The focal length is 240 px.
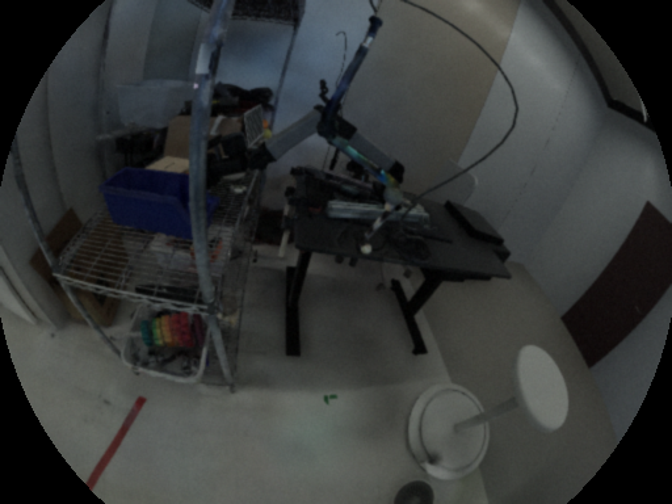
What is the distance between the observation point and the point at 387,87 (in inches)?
53.13

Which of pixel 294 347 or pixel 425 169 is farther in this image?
pixel 425 169

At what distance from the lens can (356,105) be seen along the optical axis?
4.681 feet

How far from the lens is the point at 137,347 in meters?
0.678

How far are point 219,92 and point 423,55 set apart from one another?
138.4 cm

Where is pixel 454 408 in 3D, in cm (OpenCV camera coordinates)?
(67.0, 88.5, 100.5)

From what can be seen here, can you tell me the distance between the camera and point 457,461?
75.3 cm

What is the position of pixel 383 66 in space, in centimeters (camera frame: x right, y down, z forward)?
(32.8, -127.3, 124.2)

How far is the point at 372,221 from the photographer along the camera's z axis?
2.669 ft

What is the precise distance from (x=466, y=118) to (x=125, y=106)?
2438 mm

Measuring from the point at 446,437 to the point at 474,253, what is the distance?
37.80 inches

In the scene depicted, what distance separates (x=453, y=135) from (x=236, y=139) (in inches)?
69.99

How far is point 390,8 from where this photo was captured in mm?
936

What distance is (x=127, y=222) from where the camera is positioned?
489 millimetres

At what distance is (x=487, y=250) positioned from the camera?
40.25 inches

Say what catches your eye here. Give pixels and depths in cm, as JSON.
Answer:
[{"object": "round footed stool", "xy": [450, 439], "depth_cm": 85.4}, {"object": "blue long plastic bin", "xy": [167, 206], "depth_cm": 46.8}, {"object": "dark flat slab", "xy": [477, 227], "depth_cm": 104.9}]

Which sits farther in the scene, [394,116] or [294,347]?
[394,116]
